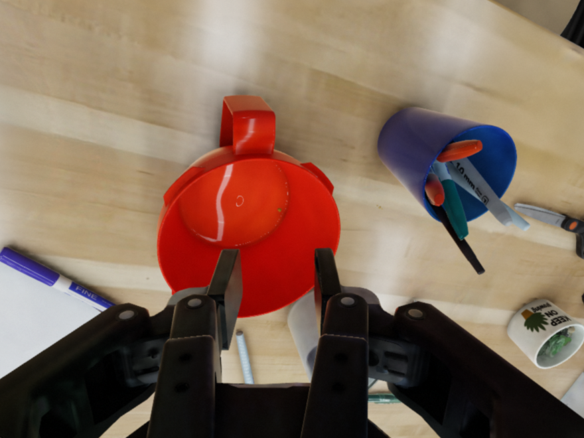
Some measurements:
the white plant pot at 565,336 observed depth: 55.8 cm
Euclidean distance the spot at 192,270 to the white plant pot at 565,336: 51.5 cm
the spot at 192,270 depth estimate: 34.4 cm
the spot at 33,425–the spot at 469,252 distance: 28.4 cm
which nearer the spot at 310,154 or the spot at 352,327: The spot at 352,327
